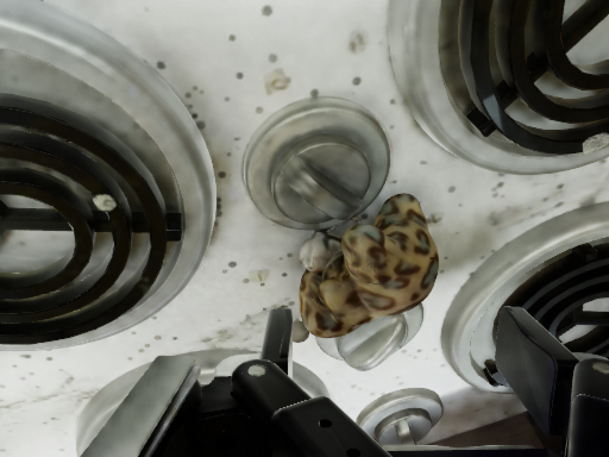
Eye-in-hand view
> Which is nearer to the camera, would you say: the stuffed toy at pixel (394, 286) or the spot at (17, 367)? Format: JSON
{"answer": "stuffed toy at pixel (394, 286)"}
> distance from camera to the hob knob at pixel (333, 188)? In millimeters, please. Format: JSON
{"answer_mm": 166}
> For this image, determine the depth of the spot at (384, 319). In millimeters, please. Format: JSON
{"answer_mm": 225}
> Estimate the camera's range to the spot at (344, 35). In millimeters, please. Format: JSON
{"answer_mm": 153}
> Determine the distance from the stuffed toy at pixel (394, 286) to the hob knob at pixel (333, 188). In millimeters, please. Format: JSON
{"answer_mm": 38}
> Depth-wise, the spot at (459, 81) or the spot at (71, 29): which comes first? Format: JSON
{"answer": "spot at (71, 29)"}
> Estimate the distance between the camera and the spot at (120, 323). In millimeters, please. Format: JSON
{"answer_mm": 194}
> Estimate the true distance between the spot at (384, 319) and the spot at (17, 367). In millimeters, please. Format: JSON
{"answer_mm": 162}
